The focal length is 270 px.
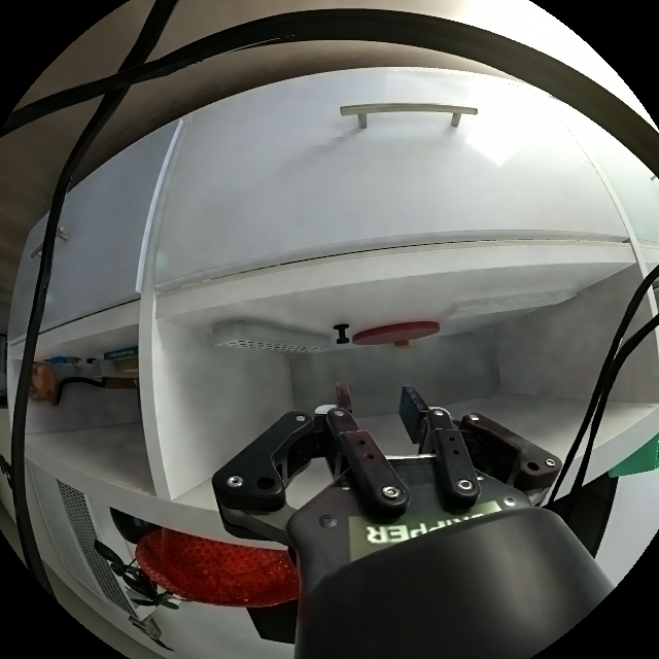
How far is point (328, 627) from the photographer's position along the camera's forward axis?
2.4 cm

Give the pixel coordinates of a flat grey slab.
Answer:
[498, 303]

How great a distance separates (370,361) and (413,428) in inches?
18.70

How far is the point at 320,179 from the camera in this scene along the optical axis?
0.640ft

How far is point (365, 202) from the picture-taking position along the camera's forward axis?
0.611 feet

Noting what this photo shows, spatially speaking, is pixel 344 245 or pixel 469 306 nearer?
pixel 344 245

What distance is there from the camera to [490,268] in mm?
172

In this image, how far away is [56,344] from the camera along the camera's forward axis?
0.23 metres

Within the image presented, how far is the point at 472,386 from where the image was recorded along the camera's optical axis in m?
0.56

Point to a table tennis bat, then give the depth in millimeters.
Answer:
(402,330), 355 millimeters

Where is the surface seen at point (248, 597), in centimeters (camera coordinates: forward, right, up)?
(16.0, -8.1, -27.0)

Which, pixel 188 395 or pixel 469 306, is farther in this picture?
pixel 469 306

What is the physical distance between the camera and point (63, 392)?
403 mm

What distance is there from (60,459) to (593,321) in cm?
77.5

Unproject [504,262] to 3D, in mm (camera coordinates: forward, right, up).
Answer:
(171, 136, 52)

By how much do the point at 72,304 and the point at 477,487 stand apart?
39.9 centimetres

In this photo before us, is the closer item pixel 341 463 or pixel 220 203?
pixel 341 463

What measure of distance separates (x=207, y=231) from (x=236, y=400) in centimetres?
22.8

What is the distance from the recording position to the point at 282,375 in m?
0.56
